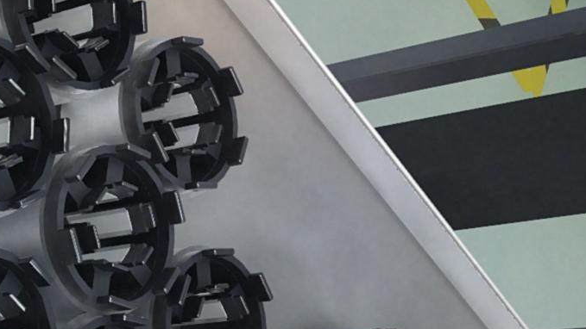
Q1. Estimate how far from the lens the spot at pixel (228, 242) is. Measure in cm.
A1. About 34.5 centimeters from the camera.

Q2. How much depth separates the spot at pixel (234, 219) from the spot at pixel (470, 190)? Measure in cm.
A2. By about 56.0 centimeters.

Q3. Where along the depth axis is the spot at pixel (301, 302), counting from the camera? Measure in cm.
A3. The camera is 36.6 centimeters from the spot at pixel (301, 302).

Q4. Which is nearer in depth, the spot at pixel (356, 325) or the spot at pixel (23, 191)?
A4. The spot at pixel (23, 191) is closer.

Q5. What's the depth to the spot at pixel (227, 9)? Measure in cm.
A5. 35.8 centimeters or so.

